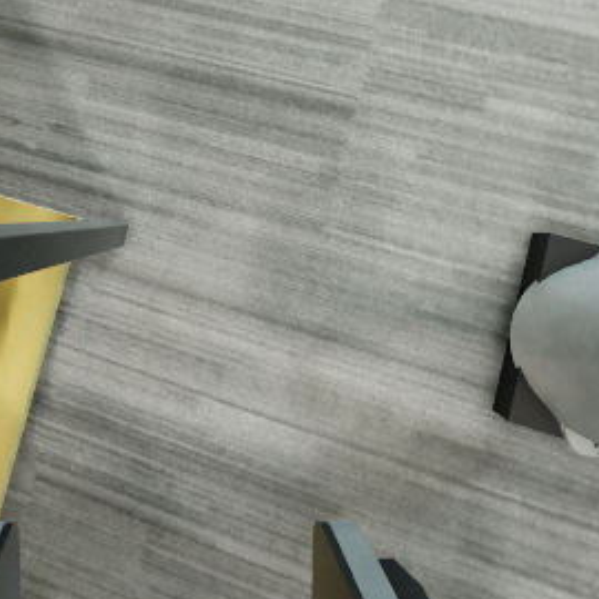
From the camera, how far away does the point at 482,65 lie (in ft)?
1.678

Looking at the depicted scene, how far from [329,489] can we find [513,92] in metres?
0.425

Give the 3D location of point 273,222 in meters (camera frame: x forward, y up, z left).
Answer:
(0.507, 0.086, 0.031)

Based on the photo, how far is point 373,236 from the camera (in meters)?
0.524

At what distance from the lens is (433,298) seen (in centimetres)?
54.2

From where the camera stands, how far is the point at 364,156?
509 mm

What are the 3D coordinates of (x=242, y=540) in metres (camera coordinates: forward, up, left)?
(0.554, -0.216, 0.070)

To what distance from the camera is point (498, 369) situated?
561mm

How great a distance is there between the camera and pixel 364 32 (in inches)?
19.21

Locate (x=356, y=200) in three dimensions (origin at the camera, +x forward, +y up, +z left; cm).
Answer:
(51.5, 10.9, -5.0)

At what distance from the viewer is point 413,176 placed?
0.520m

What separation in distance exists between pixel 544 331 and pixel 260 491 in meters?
0.293

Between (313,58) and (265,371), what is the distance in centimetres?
32.3

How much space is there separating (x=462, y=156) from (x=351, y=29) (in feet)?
0.549

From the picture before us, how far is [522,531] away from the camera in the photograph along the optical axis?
587mm

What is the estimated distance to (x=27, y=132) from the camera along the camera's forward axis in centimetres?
44.9
